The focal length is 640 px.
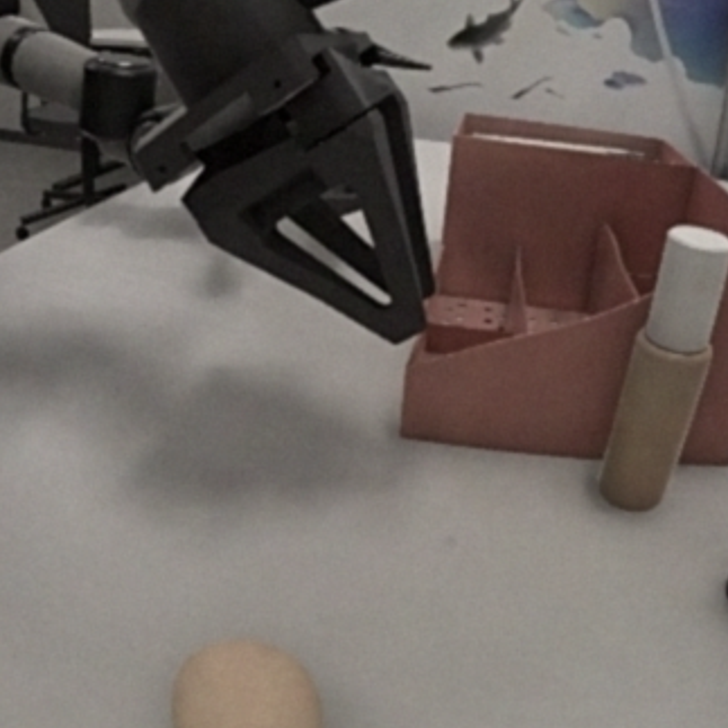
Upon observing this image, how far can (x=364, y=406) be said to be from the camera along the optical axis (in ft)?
1.05

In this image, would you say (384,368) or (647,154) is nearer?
(384,368)

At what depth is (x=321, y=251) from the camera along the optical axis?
48.9 cm

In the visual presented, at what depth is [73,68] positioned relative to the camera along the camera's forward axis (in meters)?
0.45

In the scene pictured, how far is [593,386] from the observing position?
265 mm

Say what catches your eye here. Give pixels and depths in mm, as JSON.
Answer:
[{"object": "beige foundation bottle", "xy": [638, 422], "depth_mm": 232}, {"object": "beige makeup sponge", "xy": [255, 720], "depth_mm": 141}]

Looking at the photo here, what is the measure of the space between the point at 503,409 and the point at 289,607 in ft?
0.42

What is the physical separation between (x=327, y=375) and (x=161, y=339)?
0.10m

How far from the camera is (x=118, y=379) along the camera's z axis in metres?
0.32

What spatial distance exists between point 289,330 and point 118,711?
248 mm

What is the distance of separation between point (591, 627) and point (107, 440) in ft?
0.69

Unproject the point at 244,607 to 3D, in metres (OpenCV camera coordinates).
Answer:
(-0.042, 0.085, 0.212)

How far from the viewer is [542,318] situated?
40.6 cm

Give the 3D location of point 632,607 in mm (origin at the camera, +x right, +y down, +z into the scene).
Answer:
(92, 94, 211)

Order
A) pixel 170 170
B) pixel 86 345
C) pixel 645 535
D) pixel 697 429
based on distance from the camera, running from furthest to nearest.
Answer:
1. pixel 86 345
2. pixel 697 429
3. pixel 645 535
4. pixel 170 170

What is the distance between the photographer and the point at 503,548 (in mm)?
240

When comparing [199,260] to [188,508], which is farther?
[199,260]

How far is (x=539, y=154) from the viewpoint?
0.37 metres
